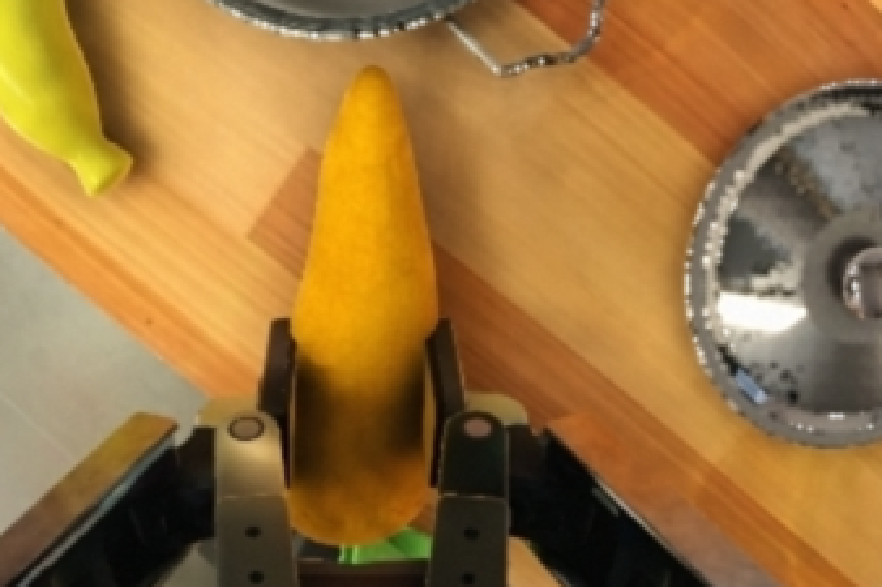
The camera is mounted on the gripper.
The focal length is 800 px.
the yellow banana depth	18 cm
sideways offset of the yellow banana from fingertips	8 cm to the left
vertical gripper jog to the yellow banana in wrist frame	7 cm up
